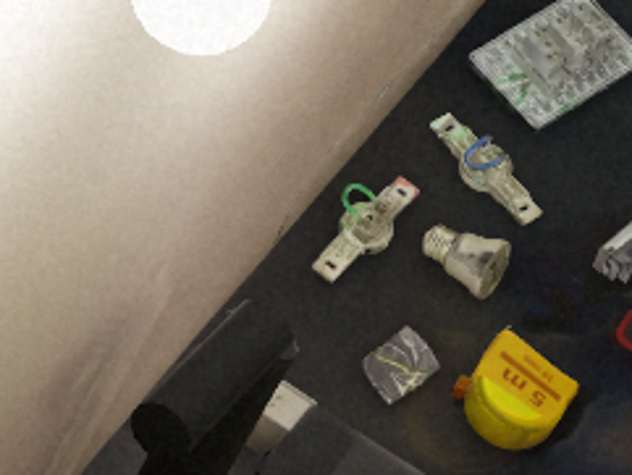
Say the depth of the cream socket at column 473, row 156. Tell me briefly.
Answer:
7.1 ft, roughly.
The spot at column 64, row 11 — depth? Answer in a sentence.
Answer:
It's roughly 4.5 ft from the lens.
From where this photo was taken, how far away is the spot at column 266, row 358? Tell me briefly.
Answer:
Depth: 5.7 ft.
which is nearer, the spot at column 614, row 38 or the spot at column 129, row 14
Answer in a sentence.
Answer:
The spot at column 129, row 14 is nearer.
Distance from the spot at column 614, row 38 to the cream socket at column 473, row 156? Answer in a sentence.
Answer:
I'd say 0.6 ft.
